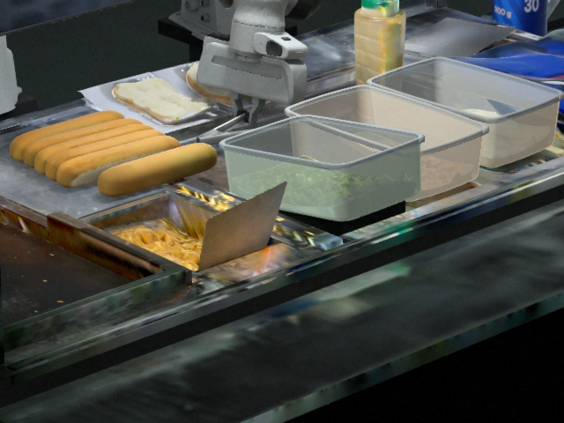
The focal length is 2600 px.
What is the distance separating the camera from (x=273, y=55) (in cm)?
428.1

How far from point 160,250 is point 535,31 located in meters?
1.219

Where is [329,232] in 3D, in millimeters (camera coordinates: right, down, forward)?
(72, 31, 3956)

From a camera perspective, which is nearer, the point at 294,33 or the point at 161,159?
the point at 161,159

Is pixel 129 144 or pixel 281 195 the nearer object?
pixel 281 195

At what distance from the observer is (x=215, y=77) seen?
14.327 ft

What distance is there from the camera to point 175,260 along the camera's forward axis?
394.6 centimetres

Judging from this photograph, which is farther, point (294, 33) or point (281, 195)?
point (294, 33)

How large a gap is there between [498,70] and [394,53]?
19.6cm

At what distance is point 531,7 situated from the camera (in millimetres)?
4906

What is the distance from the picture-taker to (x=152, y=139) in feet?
13.716

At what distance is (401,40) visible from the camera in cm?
443.5

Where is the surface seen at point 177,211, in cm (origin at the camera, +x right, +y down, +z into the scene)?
(-16.3, -0.1, 407.2)

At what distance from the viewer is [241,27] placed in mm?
4297

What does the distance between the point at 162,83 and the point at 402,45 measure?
0.421 m

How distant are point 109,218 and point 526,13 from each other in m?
1.219

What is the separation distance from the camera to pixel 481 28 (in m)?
4.844
